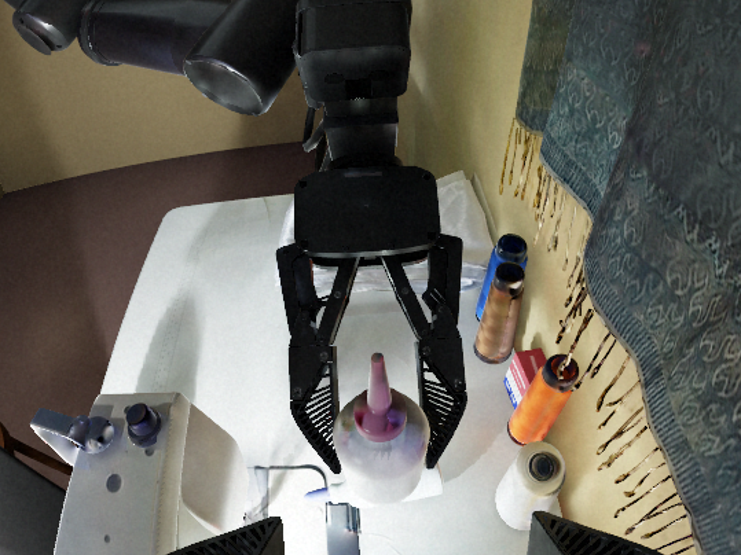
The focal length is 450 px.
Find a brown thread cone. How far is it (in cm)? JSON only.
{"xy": [494, 329], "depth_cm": 47.4}
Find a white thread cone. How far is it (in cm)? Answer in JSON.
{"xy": [516, 499], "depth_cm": 33.5}
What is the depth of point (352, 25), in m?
0.15
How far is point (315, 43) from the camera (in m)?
0.15
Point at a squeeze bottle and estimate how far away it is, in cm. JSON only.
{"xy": [363, 473], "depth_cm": 19.5}
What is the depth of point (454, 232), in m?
0.60
